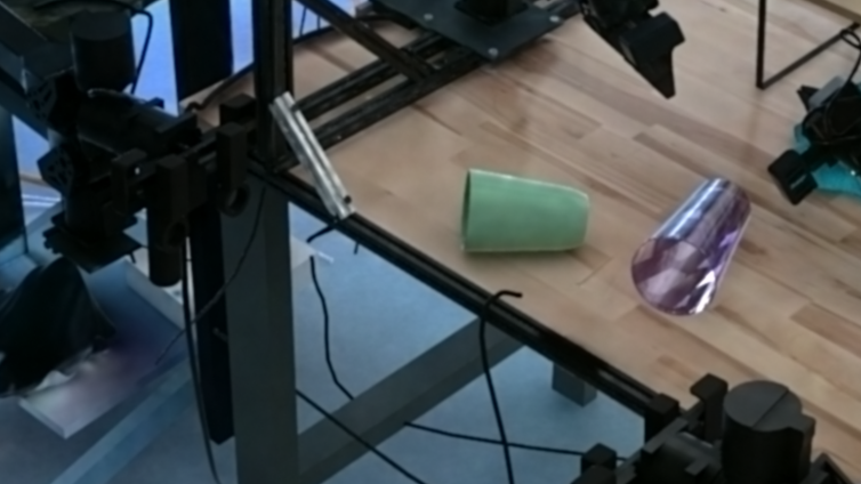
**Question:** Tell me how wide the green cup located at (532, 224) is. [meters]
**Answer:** 0.07 metres.

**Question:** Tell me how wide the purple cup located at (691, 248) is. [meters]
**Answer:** 0.08 metres.

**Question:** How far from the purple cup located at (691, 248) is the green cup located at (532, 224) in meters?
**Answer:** 0.17 metres.

